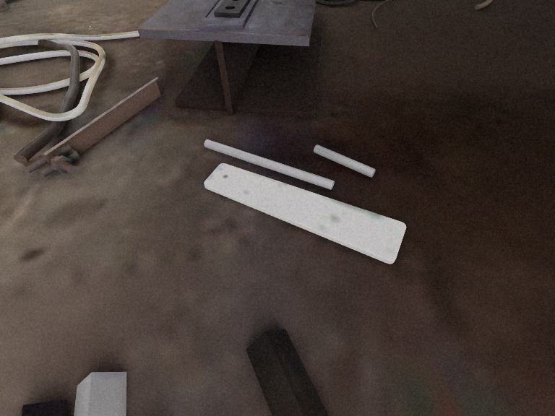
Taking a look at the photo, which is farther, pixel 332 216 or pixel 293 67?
pixel 293 67

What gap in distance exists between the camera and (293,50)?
0.535 meters

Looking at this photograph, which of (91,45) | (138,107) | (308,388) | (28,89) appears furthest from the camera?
(91,45)

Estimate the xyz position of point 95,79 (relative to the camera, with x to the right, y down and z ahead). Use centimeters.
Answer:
(-26.3, -18.5, 45.3)

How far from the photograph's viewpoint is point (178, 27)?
0.363m

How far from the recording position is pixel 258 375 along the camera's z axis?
0.696ft

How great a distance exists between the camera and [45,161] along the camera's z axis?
0.341m

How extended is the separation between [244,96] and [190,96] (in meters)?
0.076

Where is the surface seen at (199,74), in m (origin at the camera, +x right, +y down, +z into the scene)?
(-0.120, -0.207, 0.484)

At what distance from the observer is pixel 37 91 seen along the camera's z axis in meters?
0.462

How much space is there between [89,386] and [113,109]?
0.319 meters

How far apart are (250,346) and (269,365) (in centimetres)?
2.1

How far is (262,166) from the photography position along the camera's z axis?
1.148 feet

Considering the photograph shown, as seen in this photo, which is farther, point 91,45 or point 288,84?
point 91,45

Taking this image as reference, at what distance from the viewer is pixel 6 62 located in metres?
0.525

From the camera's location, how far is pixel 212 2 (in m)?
0.420

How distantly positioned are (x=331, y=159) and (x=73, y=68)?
0.417 meters

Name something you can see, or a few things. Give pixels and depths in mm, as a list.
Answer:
- brown metal bar (113, 117): 399 mm
- dark cable (71, 94): 442 mm
- steel beam (238, 79): 437 mm
- white flat bar (286, 197): 314 mm
- dark bar (280, 380): 200 mm
